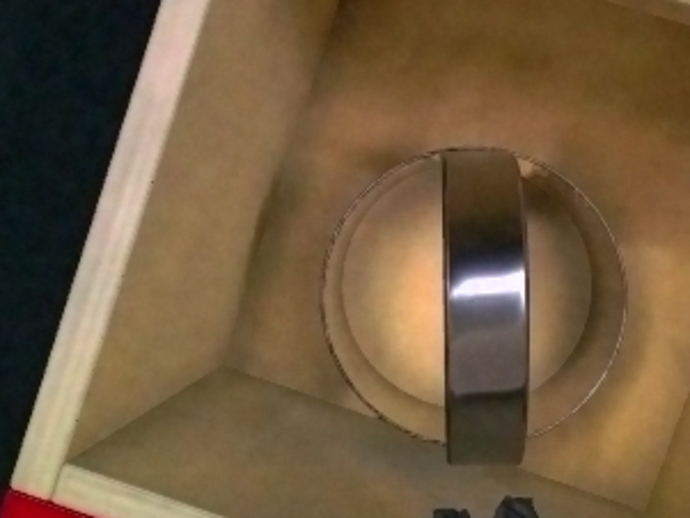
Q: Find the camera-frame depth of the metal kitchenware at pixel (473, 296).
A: Roughly 12.5 centimeters.
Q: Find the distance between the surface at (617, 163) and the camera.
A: The camera is 19.6 centimeters from the surface at (617, 163).
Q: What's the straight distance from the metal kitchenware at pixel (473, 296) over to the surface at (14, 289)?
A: Straight line: 13.7 centimeters.
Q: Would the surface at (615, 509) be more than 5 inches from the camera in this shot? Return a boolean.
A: true
